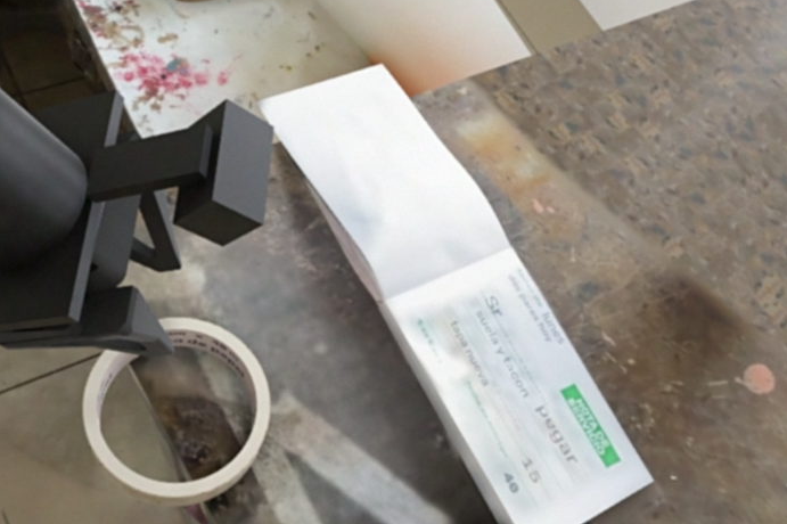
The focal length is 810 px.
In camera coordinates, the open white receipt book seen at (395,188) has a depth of 51 cm.
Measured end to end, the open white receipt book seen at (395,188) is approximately 32 cm.
